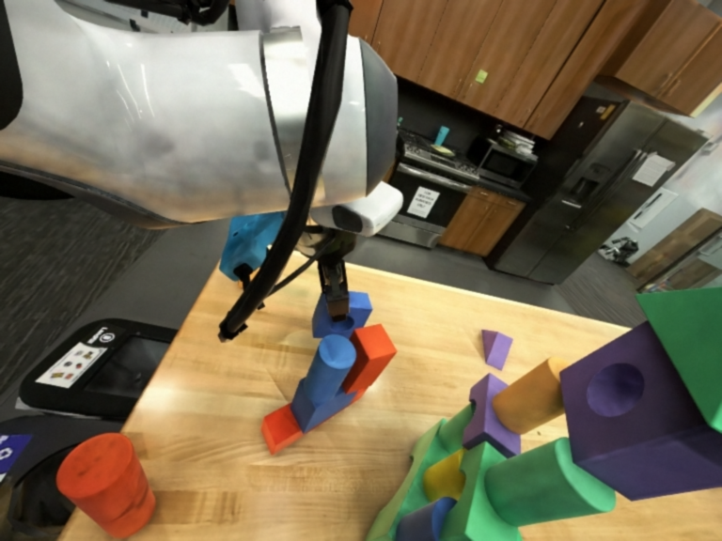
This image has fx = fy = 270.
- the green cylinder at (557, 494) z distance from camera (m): 0.163
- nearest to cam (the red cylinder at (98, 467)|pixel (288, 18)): pixel (288, 18)
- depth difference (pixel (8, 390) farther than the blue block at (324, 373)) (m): 0.766
